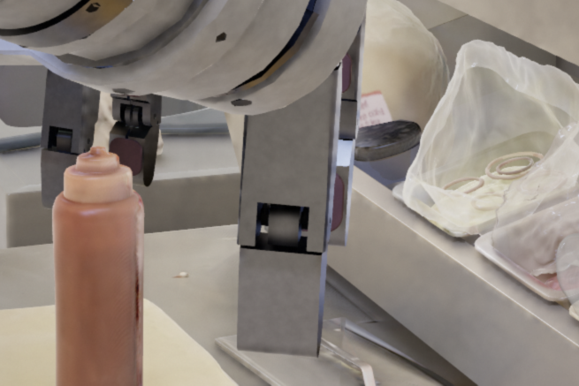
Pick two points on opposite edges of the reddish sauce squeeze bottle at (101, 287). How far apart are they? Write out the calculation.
Physical size ≈ 6.8 cm
Endpoints: (55, 287), (143, 287)
Size in pixels = 143 - 55 = 88 px
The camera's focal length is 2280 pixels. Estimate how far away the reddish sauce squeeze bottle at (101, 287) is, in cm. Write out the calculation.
Depth = focal length * physical size / size in pixels = 2280 * 6.8 / 88 = 176.2 cm
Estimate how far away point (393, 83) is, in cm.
217.4
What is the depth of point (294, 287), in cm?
91.4
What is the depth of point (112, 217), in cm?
173.1
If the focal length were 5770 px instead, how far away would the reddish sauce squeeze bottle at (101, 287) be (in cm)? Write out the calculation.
Depth = focal length * physical size / size in pixels = 5770 * 6.8 / 88 = 445.9 cm
